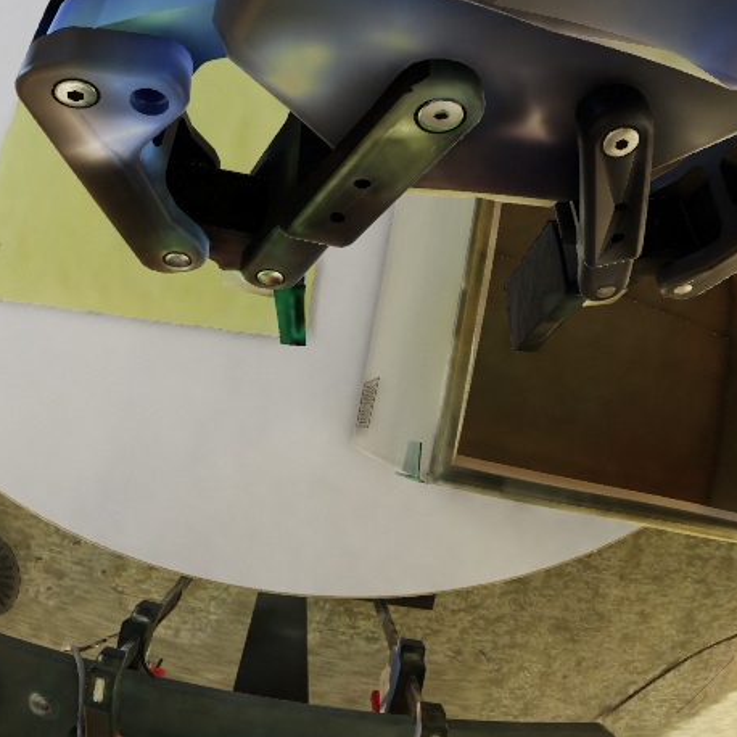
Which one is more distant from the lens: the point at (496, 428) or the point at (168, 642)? The point at (168, 642) is the more distant one.
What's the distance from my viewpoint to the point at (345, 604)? Its depth is about 1159 millimeters.
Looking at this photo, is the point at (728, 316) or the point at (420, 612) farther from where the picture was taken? I'd go with the point at (420, 612).
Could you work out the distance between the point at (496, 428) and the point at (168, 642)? Estimated: 980 millimeters.
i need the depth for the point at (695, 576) I'd estimate 1258 millimeters.
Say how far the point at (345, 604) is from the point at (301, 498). 795 millimeters or so.
